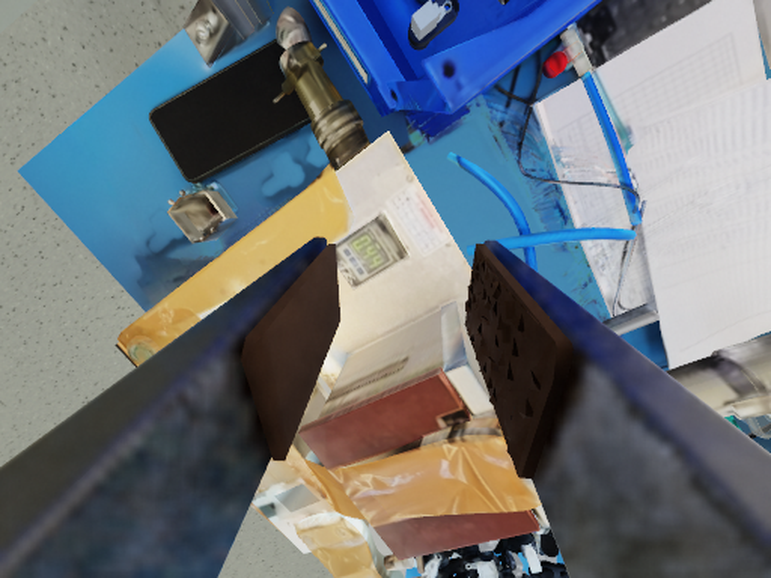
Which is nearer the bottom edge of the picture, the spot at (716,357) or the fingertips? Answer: The spot at (716,357) is closer to the bottom edge than the fingertips.
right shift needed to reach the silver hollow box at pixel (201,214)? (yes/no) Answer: no
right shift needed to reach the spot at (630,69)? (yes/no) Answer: yes
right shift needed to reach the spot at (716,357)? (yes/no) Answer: yes
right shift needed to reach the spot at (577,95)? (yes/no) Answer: yes
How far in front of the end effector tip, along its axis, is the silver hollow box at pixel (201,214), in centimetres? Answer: About 25.3 cm along the axis.
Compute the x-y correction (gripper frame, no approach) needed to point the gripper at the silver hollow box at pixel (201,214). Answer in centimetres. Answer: It's 23.4 cm left and 2.7 cm down.
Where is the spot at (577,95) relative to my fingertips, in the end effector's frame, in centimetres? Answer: It's 18.0 cm right, 9.3 cm up and 30.6 cm forward.
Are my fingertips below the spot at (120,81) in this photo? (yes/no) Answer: Yes.
